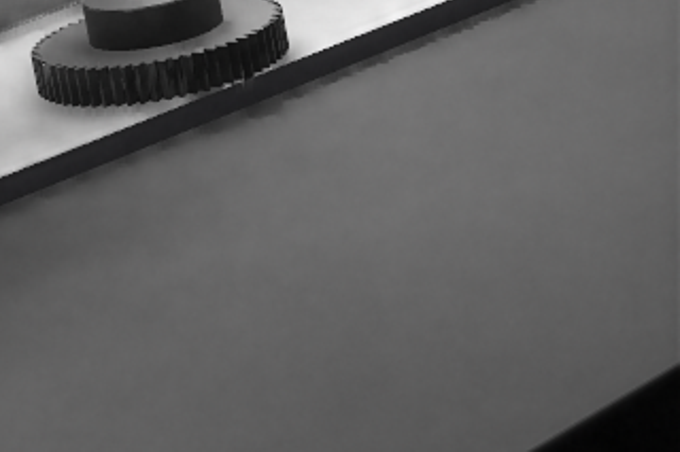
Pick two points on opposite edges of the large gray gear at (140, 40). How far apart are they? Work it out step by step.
Real span: about 6.2 cm
Edges: (31, 62), (282, 12)
Span in the image = sqrt((282 - 31)^2 + (62 - 12)^2) = 256 px
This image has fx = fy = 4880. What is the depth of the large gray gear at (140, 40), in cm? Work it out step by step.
Distance from the camera = focal length * real span / span in the image = 4880 * 6.2 / 256 = 118.2 cm
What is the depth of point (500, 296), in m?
0.989
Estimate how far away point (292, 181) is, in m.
1.099
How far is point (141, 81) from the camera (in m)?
1.163
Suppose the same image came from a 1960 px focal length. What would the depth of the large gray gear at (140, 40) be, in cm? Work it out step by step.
Distance from the camera = focal length * real span / span in the image = 1960 * 6.2 / 256 = 47.5 cm
